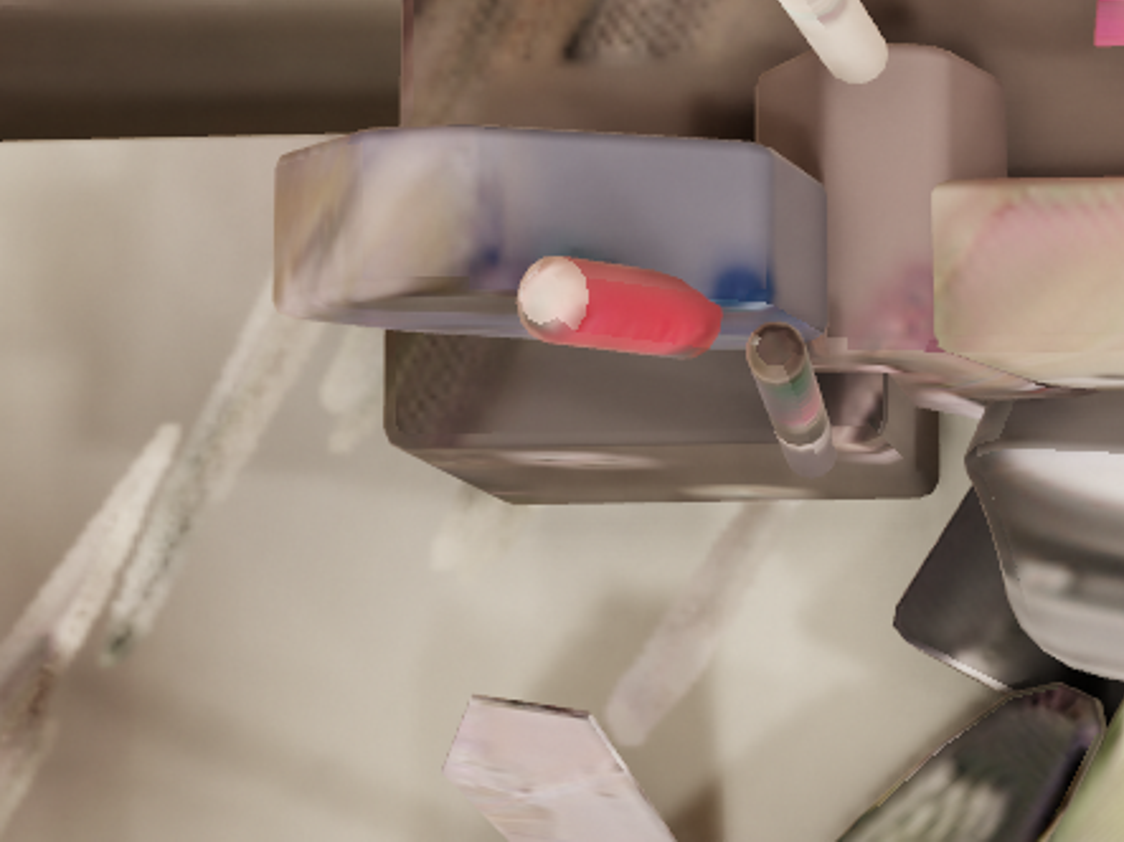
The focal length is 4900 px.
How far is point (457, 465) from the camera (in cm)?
65.8
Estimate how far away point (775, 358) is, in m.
0.57
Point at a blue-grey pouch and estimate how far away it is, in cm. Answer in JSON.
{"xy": [706, 267], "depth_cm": 57.7}
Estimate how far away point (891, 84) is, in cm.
61.9
